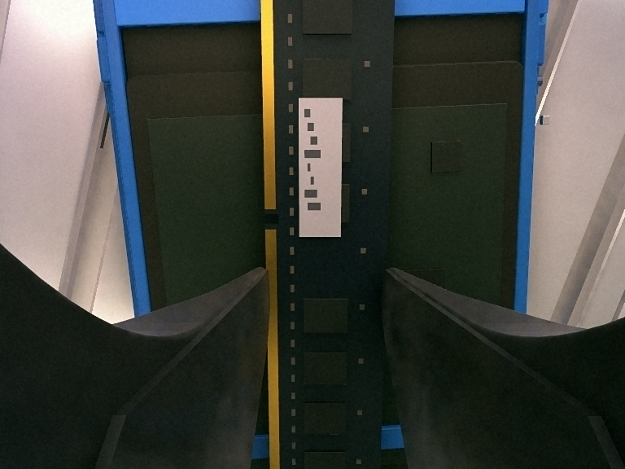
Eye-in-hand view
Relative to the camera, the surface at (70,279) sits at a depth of 0.179 m.
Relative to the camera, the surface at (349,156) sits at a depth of 0.123 m.
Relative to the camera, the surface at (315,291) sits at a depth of 0.131 m.
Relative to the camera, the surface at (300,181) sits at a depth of 0.124 m.
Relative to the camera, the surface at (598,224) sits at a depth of 0.186 m.
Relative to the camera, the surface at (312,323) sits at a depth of 0.132 m.
